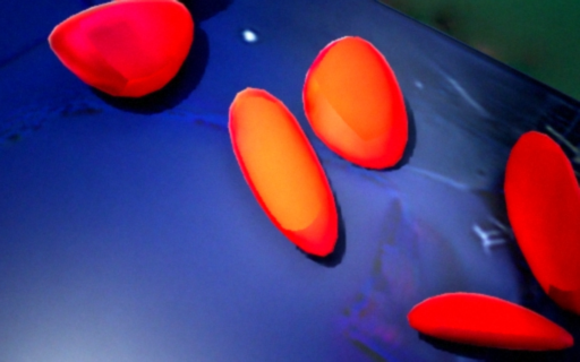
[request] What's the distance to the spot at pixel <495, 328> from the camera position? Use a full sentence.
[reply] The camera sees the spot at pixel <495, 328> at a depth of 251mm.
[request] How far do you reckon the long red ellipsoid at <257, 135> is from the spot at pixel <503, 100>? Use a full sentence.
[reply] The distance from the long red ellipsoid at <257, 135> to the spot at pixel <503, 100> is 157mm.
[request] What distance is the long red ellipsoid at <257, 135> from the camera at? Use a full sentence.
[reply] The z-distance from the camera to the long red ellipsoid at <257, 135> is 309mm.
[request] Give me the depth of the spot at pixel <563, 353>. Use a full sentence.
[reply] The spot at pixel <563, 353> appears at a camera distance of 282mm.
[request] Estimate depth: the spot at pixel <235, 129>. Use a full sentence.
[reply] The depth of the spot at pixel <235, 129> is 318mm.
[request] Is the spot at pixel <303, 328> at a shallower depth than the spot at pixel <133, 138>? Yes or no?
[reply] yes
